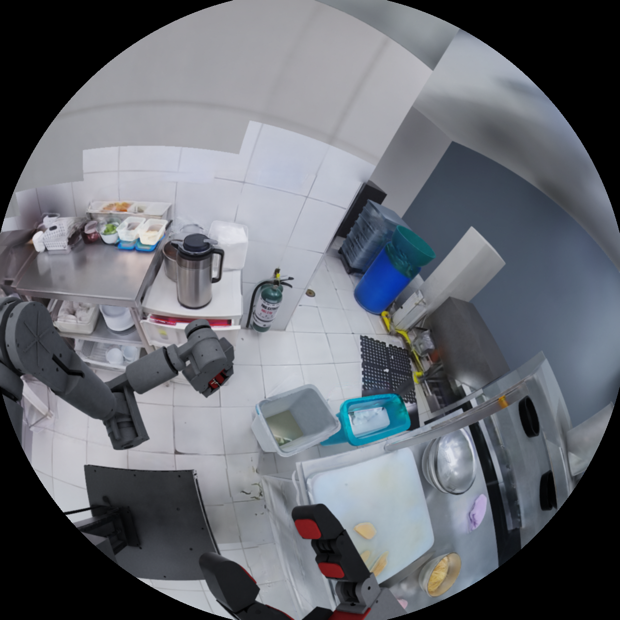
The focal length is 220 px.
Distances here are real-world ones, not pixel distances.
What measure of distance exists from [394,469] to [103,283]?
3.509 ft

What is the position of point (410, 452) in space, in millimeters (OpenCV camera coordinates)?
(303, 431, 523)

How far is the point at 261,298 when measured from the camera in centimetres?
127.0

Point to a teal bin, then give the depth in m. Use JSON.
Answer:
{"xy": [381, 410], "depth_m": 1.221}

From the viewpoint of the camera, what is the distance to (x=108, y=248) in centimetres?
58.4

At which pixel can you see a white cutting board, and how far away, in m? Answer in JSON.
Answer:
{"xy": [395, 513], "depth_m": 0.379}

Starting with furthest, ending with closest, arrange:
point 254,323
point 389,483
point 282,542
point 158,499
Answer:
point 254,323, point 282,542, point 158,499, point 389,483

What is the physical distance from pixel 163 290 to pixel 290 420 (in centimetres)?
98.4

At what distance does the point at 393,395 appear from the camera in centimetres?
121.5

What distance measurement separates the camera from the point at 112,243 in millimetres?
602

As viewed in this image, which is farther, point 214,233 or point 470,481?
point 214,233

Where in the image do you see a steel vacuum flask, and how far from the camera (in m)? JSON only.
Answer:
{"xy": [195, 267], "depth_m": 0.637}

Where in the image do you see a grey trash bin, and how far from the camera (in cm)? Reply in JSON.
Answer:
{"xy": [307, 407], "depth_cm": 110.9}

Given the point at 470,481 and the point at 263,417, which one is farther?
the point at 263,417

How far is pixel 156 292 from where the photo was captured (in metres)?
0.702

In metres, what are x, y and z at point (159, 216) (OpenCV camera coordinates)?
(-0.604, -0.376, 0.684)

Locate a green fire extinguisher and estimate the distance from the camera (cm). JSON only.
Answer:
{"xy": [270, 298], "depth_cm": 125.4}

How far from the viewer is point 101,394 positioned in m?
0.223

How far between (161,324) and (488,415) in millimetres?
978

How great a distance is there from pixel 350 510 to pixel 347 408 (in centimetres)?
70.6

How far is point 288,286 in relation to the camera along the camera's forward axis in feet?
4.163

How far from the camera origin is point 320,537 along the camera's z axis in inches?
5.90
